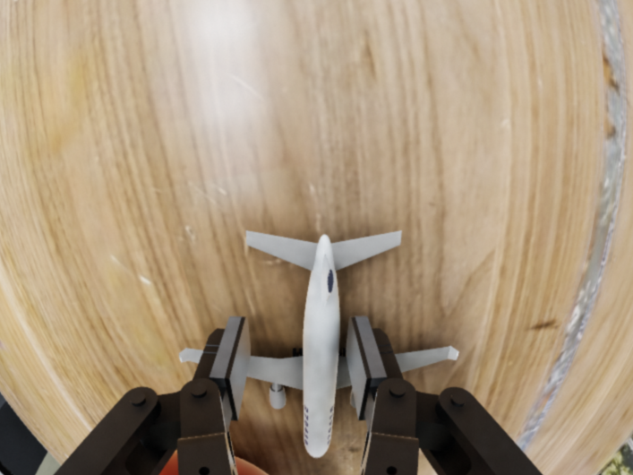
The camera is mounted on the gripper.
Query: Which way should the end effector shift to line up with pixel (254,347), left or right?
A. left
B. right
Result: A
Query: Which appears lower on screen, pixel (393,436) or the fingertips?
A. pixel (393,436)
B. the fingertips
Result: A
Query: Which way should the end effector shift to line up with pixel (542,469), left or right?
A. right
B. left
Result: A
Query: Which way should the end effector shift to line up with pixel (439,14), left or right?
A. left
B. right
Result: B
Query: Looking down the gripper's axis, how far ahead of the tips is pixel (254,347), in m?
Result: 0.022 metres
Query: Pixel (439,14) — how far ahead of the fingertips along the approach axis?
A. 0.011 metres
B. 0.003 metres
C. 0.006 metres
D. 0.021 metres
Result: D
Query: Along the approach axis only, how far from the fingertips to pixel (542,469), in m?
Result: 0.016 metres
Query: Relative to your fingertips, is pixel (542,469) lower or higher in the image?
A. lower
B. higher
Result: A
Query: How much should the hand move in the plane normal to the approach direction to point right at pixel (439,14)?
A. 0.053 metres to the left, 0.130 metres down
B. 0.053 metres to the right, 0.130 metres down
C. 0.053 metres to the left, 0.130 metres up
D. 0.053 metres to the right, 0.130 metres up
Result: D
